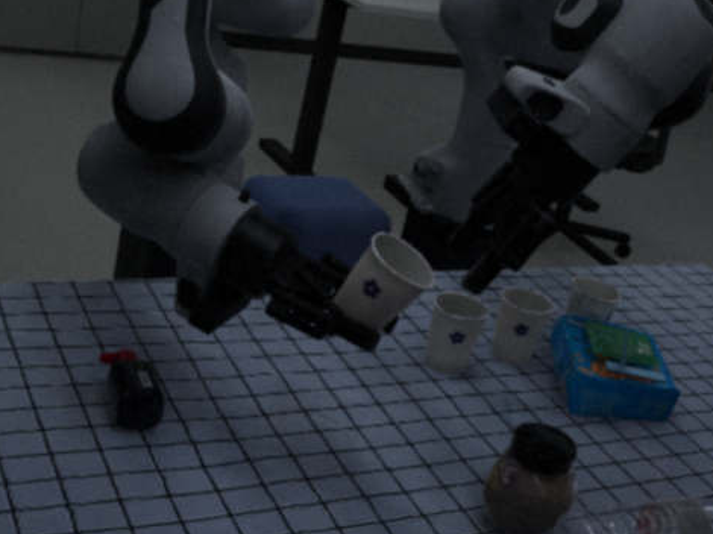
**Question:** Distance from camera: which is greater, the clear plastic bottle at (622, 528) or the paper cup at (590, 301)?
[A] the paper cup
[B] the clear plastic bottle
**Answer:** A

**Question:** How far does the camera sit from the spot at (510, 90)?
[A] 56 centimeters
[B] 97 centimeters
[C] 19 centimeters
[D] 32 centimeters
**Answer:** B

**Question:** Determine whether the dark bottle at (132, 380) is positioned at a distance of less than 50 centimeters from the camera.
[A] Yes
[B] No
**Answer:** B

**Question:** Not the pixel distance, the real one: how far is the paper cup at (590, 301) from the jar at (510, 483)?
[A] 47 centimeters
[B] 79 centimeters
**Answer:** A

**Question:** Which has the lower depth value, the jar at (510, 483) or the spot at (618, 393)?
[A] the spot at (618, 393)
[B] the jar at (510, 483)
**Answer:** B

**Question:** Which has the larger distance to the camera, the spot at (492, 202) or the spot at (452, 194)?
[A] the spot at (492, 202)
[B] the spot at (452, 194)
**Answer:** B

